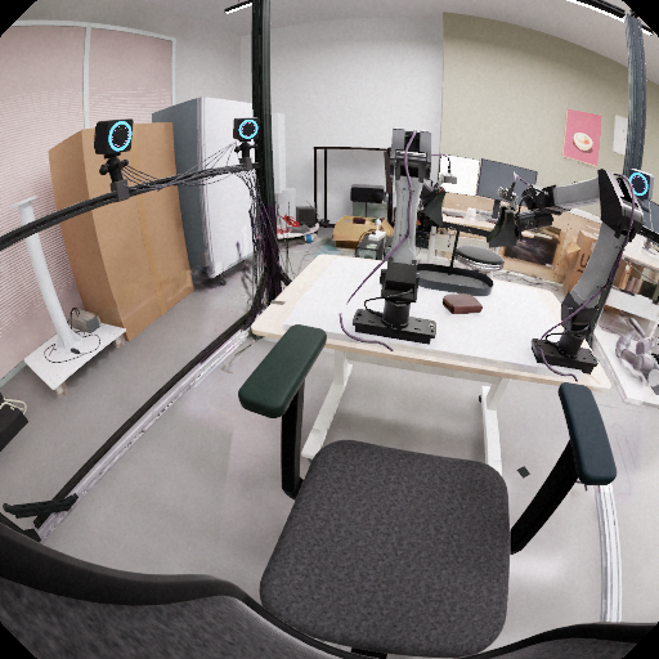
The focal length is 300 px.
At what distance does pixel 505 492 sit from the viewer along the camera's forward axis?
537 millimetres

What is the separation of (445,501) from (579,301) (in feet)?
1.741

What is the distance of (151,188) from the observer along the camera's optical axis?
94.1cm

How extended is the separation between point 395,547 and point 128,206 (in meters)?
2.107

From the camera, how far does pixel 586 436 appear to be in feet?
1.226

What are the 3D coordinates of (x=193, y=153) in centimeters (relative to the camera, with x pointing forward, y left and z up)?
(172.3, 94.5, 122.3)

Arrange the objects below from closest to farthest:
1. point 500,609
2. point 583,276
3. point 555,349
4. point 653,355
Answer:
point 500,609 → point 583,276 → point 555,349 → point 653,355

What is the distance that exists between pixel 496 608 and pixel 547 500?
0.229 meters

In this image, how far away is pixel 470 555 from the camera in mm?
426

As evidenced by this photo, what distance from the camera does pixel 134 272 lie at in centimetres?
169.5

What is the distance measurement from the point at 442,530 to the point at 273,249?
5.827 ft

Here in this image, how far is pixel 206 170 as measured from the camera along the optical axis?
1.225 metres

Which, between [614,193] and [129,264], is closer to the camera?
[614,193]

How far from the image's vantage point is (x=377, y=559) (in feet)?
1.451

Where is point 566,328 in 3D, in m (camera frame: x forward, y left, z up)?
(0.559, -0.556, 0.002)

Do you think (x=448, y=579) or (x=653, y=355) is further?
(x=653, y=355)

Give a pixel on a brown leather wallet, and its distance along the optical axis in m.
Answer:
[449, 304], 0.799 m

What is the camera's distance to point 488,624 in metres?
0.297

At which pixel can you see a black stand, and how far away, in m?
(473,282), 0.978 m
